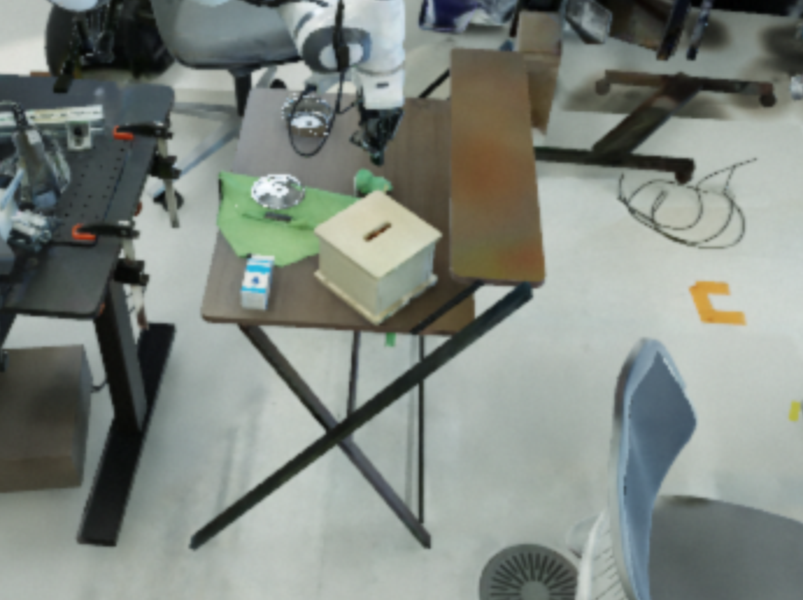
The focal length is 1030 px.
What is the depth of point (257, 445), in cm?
234.0
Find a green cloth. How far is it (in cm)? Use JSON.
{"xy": [278, 229], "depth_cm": 181.3}
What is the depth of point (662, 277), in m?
2.766
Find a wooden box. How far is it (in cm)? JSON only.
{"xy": [345, 254], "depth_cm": 162.6}
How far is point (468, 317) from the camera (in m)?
1.693
